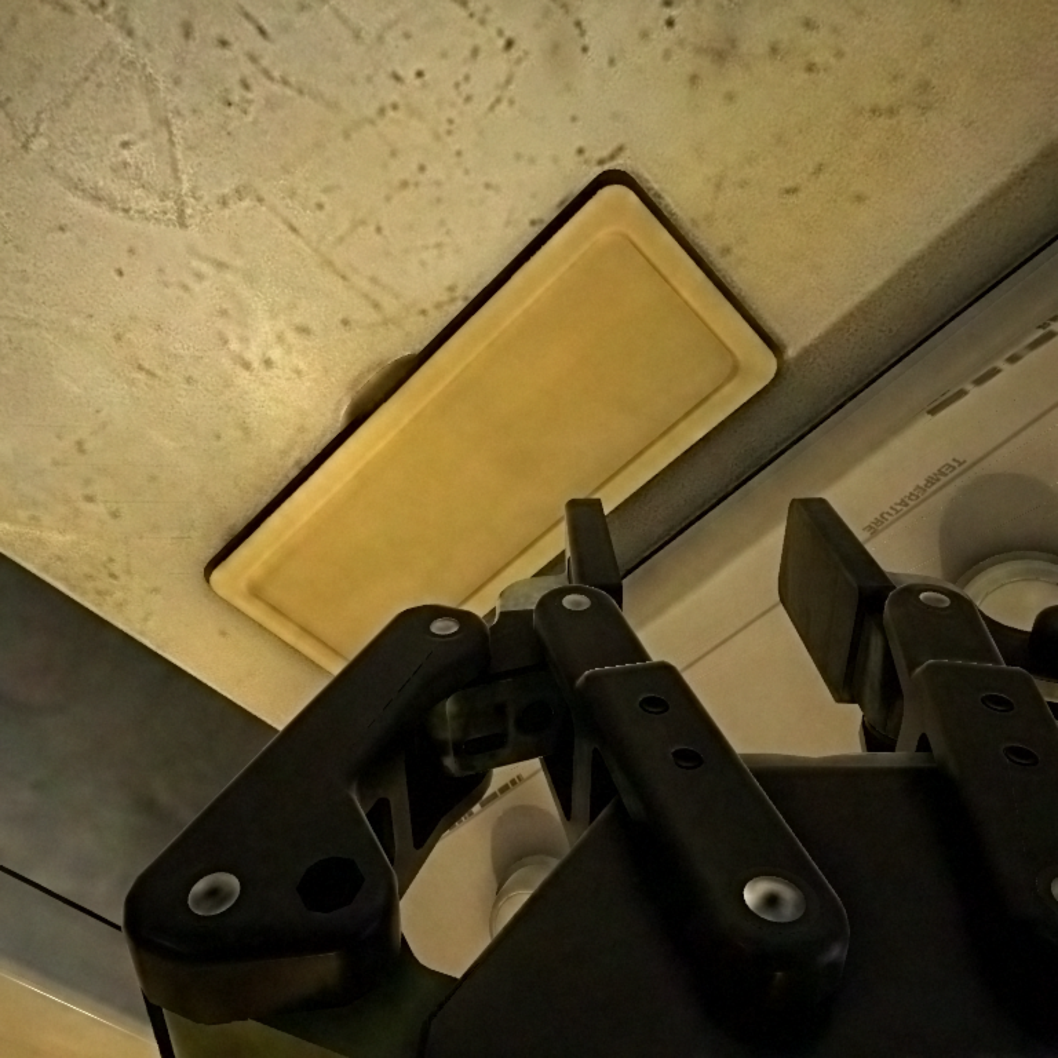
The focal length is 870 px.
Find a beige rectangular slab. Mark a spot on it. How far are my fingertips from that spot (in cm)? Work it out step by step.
Where the fingertips would meet: at (691, 541), depth: about 16.9 cm
Beige rectangular slab: at (492, 419), depth: about 31.4 cm
Ahead = object depth - fingertip depth = 31.4 - 16.9 = 14.5 cm
Right of the fingertips: about -4.5 cm
Down from the fingertips: about -4.2 cm
Distance = sqrt(ahead^2 + right^2 + down^2) = sqrt(14.5^2 + (-4.5)^2 + (-4.2)^2) = 15.8 cm
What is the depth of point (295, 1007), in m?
0.075
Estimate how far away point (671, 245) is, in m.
0.283
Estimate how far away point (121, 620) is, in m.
0.362
